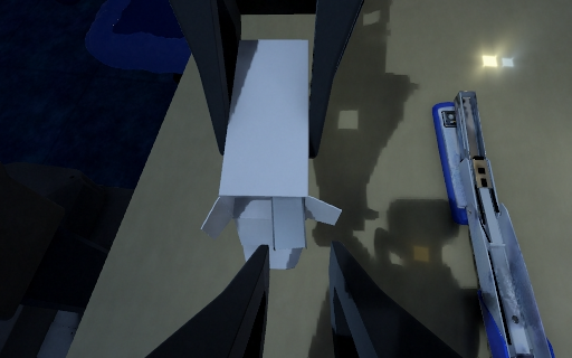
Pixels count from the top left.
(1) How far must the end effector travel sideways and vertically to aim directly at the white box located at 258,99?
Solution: Left 0.017 meters; up 0.043 meters
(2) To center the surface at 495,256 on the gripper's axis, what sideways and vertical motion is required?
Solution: Right 0.144 meters; down 0.087 meters
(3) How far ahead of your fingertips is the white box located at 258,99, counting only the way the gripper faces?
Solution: Approx. 0.042 meters
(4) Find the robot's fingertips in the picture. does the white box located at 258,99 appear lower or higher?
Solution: Higher
